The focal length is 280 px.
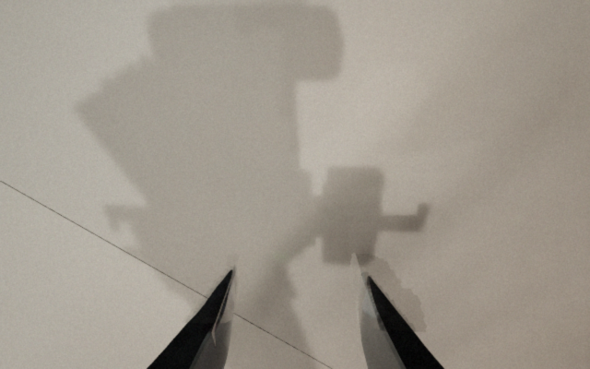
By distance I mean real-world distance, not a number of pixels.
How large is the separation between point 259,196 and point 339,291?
0.08 m

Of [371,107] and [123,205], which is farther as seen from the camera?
[123,205]

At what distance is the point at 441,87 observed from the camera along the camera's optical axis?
0.419 ft

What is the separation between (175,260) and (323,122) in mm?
128

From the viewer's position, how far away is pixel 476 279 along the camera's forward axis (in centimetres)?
17.4

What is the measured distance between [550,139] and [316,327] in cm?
17.6

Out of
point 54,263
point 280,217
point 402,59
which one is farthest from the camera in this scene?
point 54,263

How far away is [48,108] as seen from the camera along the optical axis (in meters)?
0.14

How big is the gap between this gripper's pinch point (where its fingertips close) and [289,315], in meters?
0.10

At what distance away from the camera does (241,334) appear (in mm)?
210

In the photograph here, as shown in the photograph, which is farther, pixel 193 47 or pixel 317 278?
pixel 317 278

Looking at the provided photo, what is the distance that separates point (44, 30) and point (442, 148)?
0.633 ft

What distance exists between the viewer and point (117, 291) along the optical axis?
19.8cm

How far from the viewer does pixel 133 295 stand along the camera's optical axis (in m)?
0.20

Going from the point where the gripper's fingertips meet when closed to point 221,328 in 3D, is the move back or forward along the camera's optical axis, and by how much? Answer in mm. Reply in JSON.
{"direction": "back", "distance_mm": 20}

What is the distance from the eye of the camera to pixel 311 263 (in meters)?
0.18

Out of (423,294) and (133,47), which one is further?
(423,294)

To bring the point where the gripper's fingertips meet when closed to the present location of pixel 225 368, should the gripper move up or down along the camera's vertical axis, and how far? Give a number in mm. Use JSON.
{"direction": "down", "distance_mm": 111}

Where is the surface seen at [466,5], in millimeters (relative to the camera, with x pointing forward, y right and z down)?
(114, 69, -72)

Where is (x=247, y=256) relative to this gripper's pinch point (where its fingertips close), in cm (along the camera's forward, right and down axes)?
(6.4, -3.1, 0.7)

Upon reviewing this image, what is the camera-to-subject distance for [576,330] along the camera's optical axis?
187 millimetres

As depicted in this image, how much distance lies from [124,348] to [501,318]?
0.28 m

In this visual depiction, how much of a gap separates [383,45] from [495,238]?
0.12 meters

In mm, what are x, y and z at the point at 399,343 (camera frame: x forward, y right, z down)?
(81, 30, 46)

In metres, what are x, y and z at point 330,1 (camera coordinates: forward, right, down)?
(0.116, 0.015, -0.075)

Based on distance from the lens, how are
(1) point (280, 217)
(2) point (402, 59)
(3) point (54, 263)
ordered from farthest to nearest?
(3) point (54, 263), (1) point (280, 217), (2) point (402, 59)

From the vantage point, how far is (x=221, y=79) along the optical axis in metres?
0.13
